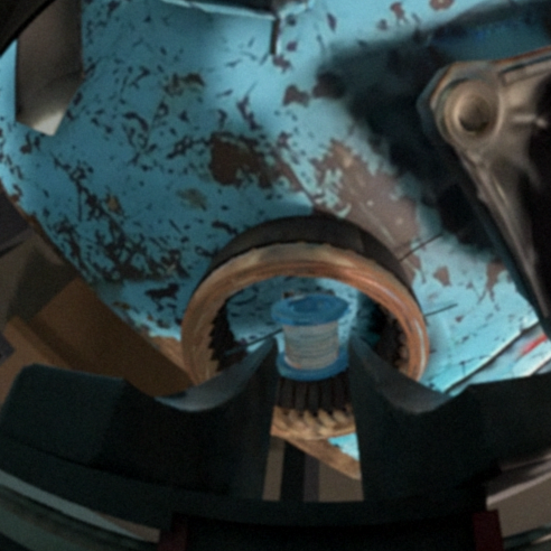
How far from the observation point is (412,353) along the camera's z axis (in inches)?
5.05

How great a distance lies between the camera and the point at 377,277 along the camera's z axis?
11.4 centimetres

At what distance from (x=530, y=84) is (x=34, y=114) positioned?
0.678 feet

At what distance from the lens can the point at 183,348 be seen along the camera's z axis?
0.141 m

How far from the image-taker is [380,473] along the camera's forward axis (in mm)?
76

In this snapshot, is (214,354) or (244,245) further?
(214,354)

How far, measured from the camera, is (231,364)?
0.166m

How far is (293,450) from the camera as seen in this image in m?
0.627

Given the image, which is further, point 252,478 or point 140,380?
point 140,380

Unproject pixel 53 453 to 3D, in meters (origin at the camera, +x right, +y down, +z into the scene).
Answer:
(-0.025, 0.020, 0.031)

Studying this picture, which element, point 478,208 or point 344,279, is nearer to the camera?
point 478,208

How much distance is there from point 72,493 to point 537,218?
109 mm

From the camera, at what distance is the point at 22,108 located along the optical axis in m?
0.134

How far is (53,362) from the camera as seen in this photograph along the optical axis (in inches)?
17.11

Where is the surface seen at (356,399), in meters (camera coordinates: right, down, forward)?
(0.028, 0.045, 0.118)

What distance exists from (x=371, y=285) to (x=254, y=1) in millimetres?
108

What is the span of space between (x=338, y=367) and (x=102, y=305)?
57.7 cm
